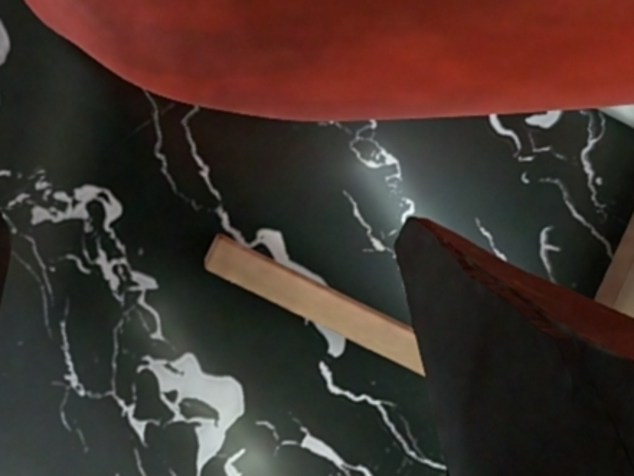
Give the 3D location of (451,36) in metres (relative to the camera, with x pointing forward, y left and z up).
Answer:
(0.098, -0.018, 0.029)

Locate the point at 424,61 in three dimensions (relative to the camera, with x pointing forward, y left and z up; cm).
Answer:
(11.3, -1.7, 2.9)

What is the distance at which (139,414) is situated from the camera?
0.24 m

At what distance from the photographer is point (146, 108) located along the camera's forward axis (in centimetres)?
23.2

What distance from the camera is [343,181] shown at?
0.806 ft

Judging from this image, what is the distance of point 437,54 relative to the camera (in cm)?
10.8

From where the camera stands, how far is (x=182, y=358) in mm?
240

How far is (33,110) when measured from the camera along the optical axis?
0.739 feet

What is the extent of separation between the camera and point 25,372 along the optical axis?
231 mm

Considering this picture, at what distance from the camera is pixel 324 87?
0.443 feet

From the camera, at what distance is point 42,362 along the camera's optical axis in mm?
232

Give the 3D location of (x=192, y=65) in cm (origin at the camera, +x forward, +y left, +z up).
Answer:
(12.4, 2.4, 3.2)

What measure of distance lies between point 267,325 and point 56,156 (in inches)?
3.77
